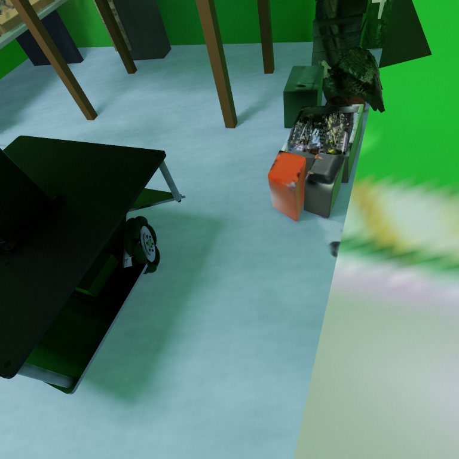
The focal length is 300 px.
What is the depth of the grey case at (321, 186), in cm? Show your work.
Real size ≈ 18.8 cm
Edge pixels: (317, 215), (327, 154)
Size in pixels = √((327 − 317)² + (215 − 154)²) = 62 px
Distance from the camera = focal length × real size / size in pixels = 300 × 18.8 / 62 = 91.0 cm
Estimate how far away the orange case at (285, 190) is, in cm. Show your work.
Real size ≈ 19.1 cm
Edge pixels: (283, 213), (289, 152)
Size in pixels = √((289 − 283)² + (213 − 152)²) = 61 px
Distance from the camera = focal length × real size / size in pixels = 300 × 19.1 / 61 = 93.9 cm
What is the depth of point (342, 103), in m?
1.226
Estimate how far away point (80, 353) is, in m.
0.673
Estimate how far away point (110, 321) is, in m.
0.706
